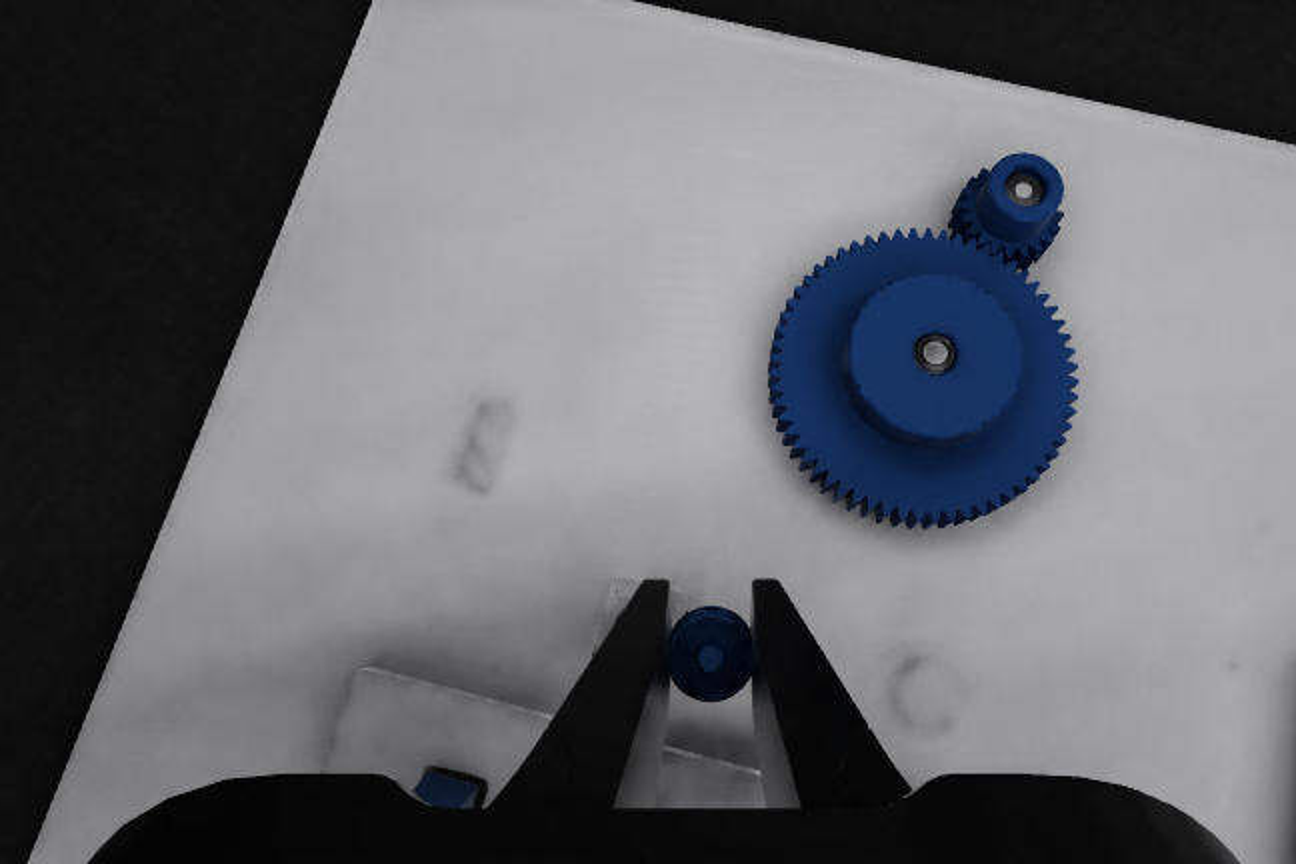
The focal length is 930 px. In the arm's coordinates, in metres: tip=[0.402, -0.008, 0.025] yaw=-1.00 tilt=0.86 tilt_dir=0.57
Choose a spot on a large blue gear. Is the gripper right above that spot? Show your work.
Large blue gear: at (991, 435)
Where the gripper would land: (709, 615)
Error right in the picture ≈ 0.057 m
Error up in the picture ≈ 0.035 m
Picture right, in the arm's axes = (cos(yaw), sin(yaw)) = (cos(-1.00), sin(-1.00)) = (0.540, -0.841)
Picture up, in the arm's axes = (-sin(yaw), cos(yaw)) = (0.841, 0.540)
Move = error right * picture right + error up * picture up = 0.057 * (0.540, -0.841) + 0.035 * (0.841, 0.540) = (0.060, -0.029) m
Target = tip + move = (0.402, -0.008) + (0.060, -0.029) = (0.462, -0.037) m
Distance to move = sqrt(0.060^2 + (-0.029)^2) = 0.067 m
Lined up (within 0.02 m)? 0.067 >= 0.02, so no
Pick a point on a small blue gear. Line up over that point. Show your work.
Small blue gear: at (983, 205)
Where the gripper would land: (709, 615)
Error right in the picture ≈ 0.057 m
Error up in the picture ≈ 0.082 m
Picture right, in the arm's axes = (cos(yaw), sin(yaw)) = (cos(-1.00), sin(-1.00)) = (0.540, -0.841)
Picture up, in the arm's axes = (-sin(yaw), cos(yaw)) = (0.841, 0.540)
Move = error right * picture right + error up * picture up = 0.057 * (0.540, -0.841) + 0.082 * (0.841, 0.540) = (0.100, -0.004) m
Target = tip + move = (0.402, -0.008) + (0.100, -0.004) = (0.502, -0.012) m
Distance to move = sqrt(0.100^2 + (-0.004)^2) = 0.100 m
Already lined up (within 0.02 m)? 0.100 >= 0.02, so no
